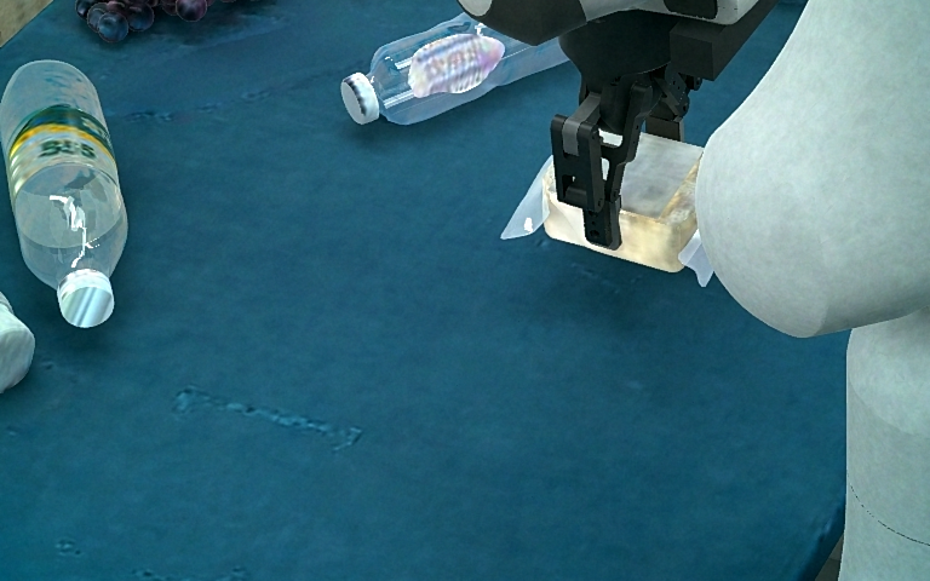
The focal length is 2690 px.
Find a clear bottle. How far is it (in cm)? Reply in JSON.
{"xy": [58, 166], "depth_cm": 163.3}
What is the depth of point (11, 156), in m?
1.68
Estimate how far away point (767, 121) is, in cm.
107.3
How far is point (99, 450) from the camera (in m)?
1.53
